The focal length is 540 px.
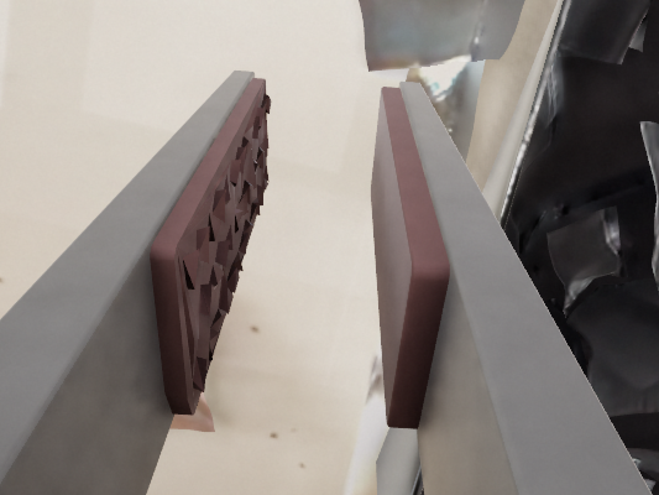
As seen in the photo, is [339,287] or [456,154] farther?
[339,287]

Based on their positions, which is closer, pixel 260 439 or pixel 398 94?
pixel 398 94

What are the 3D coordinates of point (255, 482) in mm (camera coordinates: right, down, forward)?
(-35, 112, 259)

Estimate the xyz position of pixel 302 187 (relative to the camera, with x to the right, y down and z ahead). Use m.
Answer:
(-0.011, -0.025, 0.224)

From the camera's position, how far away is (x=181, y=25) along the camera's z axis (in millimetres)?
210

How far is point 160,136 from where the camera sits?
221mm

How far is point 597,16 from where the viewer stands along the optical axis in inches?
6.40

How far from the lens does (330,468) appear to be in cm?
25.7

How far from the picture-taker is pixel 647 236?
21.3 centimetres

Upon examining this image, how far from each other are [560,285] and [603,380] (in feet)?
0.149

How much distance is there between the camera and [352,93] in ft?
0.704

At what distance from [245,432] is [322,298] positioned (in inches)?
2.96

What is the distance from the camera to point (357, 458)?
0.836 feet

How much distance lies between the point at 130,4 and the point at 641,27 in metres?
0.180

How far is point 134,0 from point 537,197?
172 mm

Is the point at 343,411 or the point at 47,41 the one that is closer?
the point at 47,41

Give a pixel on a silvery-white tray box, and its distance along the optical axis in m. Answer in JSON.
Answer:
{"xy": [514, 155], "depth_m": 0.174}

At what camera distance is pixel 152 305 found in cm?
4.5
